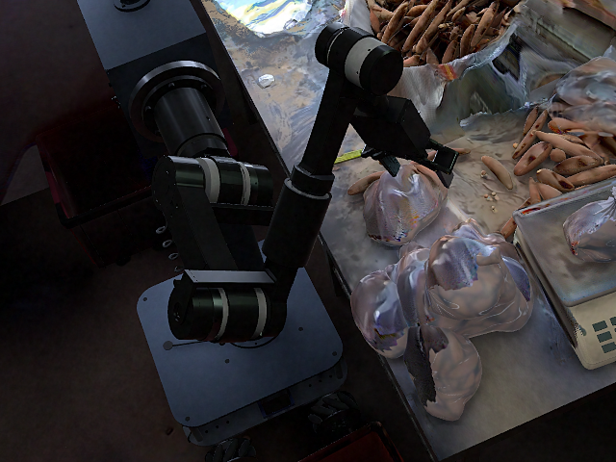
The photo places the spot at [445, 100] at a depth of 2.03 meters.
The 3D distance between the spot at [71, 35] and the sweet potato near [412, 40] comes to 1.20 meters.
The camera's distance to the sweet potato near [412, 40] comes out to 2.10 meters.
The spot at [434, 51] is at a depth of 2.08 meters.
Along the camera's viewing axis, the spot at [71, 35] is 2.73 meters out.
The camera's distance to the spot at [556, 404] comes out to 1.61 meters.
Measured from the camera, the spot at [63, 48] sits behind the spot at [527, 97] by 0.69 meters.
